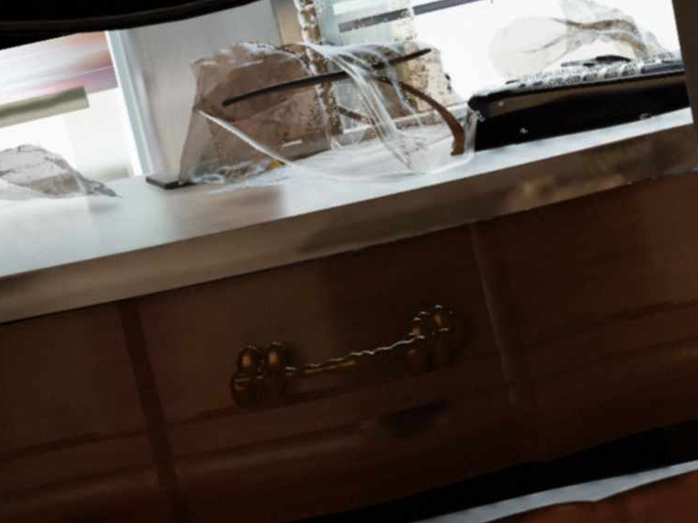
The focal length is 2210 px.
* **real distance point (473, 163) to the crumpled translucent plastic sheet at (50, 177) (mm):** 402
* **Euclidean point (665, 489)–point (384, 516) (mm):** 402
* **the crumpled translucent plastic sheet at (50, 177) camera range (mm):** 1323
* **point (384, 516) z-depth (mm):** 1317
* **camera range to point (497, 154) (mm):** 1020
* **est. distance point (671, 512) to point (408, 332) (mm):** 136
